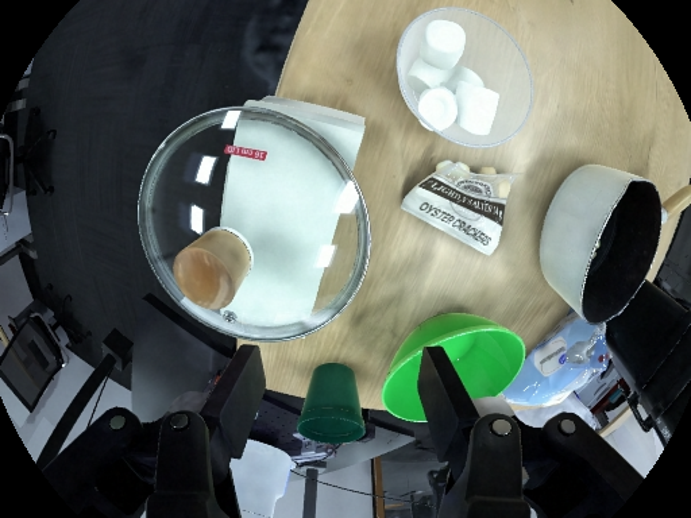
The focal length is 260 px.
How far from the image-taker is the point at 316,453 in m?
0.40

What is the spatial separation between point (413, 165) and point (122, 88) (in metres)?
1.41

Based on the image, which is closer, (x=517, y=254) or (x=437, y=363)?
(x=437, y=363)

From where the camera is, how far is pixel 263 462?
340 millimetres

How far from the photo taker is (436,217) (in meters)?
0.20

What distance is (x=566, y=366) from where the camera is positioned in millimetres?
233

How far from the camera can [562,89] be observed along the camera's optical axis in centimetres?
14.7

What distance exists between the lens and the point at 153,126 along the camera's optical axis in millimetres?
784

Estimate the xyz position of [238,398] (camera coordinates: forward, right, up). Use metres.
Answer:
(0.063, -0.031, -0.041)

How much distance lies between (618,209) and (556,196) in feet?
0.46

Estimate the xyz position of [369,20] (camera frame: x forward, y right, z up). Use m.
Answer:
(0.139, 0.019, 0.188)

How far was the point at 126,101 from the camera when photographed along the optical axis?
71.1 cm

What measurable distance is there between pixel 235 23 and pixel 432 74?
3.370 feet

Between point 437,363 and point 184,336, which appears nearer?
point 437,363

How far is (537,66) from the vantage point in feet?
0.46

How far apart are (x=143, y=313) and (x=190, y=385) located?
0.581 feet

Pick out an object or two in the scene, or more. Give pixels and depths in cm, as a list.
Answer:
- snack bag [451, 197]: 18.2 cm
- white pot [605, 285]: 20.6 cm
- marshmallow [419, 73]: 13.8 cm
- dark green cup [336, 414]: 22.1 cm
- glass lid [284, 201]: 12.9 cm
